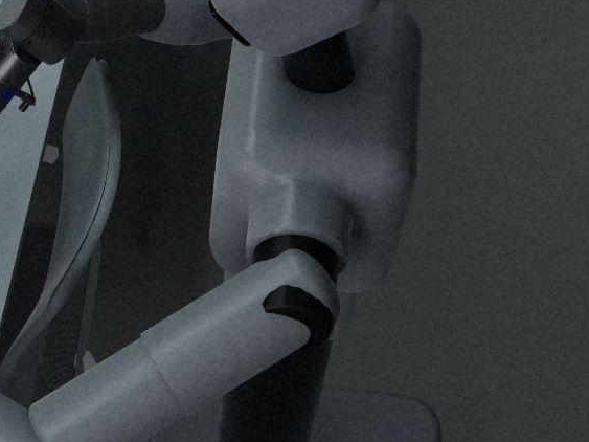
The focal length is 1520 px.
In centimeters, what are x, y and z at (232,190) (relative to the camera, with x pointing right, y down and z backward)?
(-6.1, -3.0, -149.3)

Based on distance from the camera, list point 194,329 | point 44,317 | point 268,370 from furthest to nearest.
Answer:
1. point 268,370
2. point 44,317
3. point 194,329

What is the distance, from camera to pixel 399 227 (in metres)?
1.540

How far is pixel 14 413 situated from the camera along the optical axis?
1.402m

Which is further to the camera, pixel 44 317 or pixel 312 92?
pixel 44 317

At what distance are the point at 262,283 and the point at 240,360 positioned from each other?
74 mm

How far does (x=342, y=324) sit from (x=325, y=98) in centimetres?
34.3

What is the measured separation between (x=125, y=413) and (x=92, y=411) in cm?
3.0

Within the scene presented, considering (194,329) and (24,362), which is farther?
(24,362)

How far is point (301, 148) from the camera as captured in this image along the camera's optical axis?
1462mm

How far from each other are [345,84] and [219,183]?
160mm

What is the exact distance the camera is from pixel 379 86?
1.514 m

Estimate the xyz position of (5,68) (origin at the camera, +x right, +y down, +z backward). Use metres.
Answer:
(-0.337, -0.178, -1.760)

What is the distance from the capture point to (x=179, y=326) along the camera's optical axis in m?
1.399

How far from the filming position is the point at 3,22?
1739 millimetres

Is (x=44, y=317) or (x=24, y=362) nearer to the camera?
(x=44, y=317)

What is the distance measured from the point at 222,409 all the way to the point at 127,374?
66.6 centimetres

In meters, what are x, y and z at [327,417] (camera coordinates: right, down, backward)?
(0.053, 0.311, -2.409)

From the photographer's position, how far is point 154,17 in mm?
1851

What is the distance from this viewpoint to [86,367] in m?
2.176

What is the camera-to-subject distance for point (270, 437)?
6.545 feet

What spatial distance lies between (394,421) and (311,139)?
1041 mm

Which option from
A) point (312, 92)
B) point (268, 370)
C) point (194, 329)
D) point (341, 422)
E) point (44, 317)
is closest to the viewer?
point (194, 329)
